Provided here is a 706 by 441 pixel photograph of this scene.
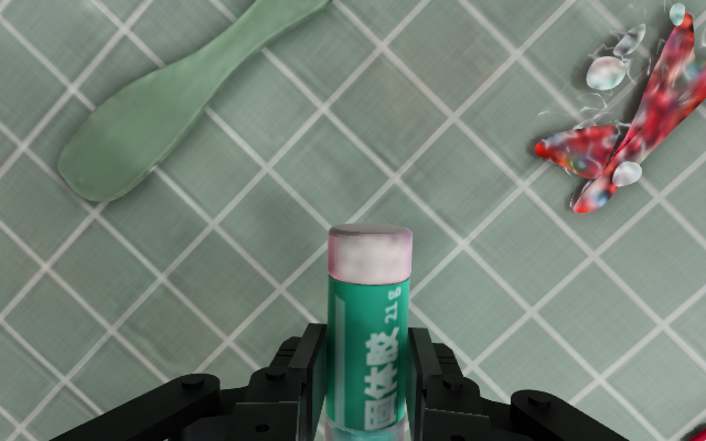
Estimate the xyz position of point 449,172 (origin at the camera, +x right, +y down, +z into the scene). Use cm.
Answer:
(4.5, -2.2, 21.5)

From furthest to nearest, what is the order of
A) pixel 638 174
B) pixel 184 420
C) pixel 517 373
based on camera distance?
pixel 517 373 > pixel 638 174 > pixel 184 420

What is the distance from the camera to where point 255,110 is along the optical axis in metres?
0.217

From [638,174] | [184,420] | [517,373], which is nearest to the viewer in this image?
[184,420]

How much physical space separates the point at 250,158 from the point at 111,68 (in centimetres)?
7.8

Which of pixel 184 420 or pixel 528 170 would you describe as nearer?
pixel 184 420

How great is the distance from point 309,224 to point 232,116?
6.3 cm

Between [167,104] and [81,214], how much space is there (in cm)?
7.2

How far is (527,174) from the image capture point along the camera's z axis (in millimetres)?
213

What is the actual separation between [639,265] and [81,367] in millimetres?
281

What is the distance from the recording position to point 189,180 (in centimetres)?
22.3

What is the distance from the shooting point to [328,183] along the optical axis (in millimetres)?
219

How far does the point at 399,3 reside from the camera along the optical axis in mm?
207

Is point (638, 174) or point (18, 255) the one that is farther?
point (18, 255)

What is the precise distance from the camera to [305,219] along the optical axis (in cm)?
22.2

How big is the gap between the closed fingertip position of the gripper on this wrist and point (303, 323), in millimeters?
85

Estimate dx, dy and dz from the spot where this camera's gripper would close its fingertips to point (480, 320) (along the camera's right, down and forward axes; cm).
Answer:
(5.7, 0.3, 7.4)

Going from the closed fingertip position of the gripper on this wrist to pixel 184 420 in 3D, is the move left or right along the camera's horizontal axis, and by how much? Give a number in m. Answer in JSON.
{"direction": "left", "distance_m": 0.040}

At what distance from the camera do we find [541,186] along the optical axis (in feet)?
0.701

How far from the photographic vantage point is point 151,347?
235 mm

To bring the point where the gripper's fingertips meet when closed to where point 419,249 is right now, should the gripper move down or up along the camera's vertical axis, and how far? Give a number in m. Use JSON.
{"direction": "up", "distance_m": 0.032}

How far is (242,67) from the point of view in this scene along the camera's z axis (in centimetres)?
21.5

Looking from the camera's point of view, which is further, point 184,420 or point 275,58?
point 275,58

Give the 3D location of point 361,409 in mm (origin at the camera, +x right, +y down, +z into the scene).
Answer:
(2, 56, 137)

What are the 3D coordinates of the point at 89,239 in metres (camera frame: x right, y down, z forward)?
(-0.131, 0.010, 0.229)

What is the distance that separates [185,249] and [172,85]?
0.078 meters

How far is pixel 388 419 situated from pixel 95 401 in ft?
0.591
